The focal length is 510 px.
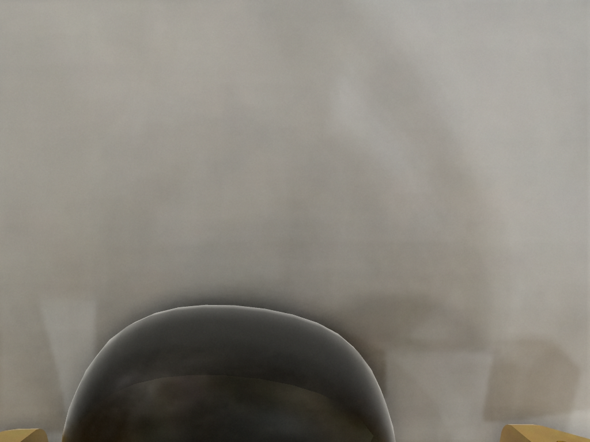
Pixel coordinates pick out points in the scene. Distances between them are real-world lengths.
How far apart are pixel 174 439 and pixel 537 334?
6.7 centimetres

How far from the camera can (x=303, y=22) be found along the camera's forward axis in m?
0.073

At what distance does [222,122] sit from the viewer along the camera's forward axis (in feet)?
0.257

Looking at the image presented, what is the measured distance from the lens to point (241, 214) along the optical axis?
0.275 ft

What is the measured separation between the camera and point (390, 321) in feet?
0.302

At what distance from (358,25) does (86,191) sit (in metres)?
0.049

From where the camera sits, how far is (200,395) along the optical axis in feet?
0.216

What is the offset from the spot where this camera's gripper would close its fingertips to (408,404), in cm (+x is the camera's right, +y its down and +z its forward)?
(2.6, -0.5, 0.8)

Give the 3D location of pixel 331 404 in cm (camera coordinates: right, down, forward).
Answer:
(0.5, 2.5, 6.8)

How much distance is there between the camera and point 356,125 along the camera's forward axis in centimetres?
7.9

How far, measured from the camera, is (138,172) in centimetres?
8.1

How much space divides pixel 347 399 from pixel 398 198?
33 millimetres

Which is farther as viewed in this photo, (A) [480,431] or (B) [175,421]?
(A) [480,431]

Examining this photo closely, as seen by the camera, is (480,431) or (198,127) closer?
(198,127)

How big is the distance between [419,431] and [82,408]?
0.211 feet

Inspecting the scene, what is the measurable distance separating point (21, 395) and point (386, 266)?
7.2cm

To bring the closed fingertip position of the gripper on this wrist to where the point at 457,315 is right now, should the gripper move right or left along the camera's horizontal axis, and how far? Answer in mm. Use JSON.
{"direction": "right", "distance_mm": 33}

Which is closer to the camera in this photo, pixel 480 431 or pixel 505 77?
pixel 505 77

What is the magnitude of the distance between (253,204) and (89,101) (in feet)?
0.096

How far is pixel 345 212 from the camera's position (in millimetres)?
84

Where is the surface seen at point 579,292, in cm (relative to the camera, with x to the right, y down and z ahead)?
(5.0, 1.3, 9.1)

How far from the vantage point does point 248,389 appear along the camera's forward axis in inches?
2.61

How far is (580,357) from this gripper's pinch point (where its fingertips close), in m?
0.059

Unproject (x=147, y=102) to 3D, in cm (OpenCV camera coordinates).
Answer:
(-2.2, -1.8, 7.7)
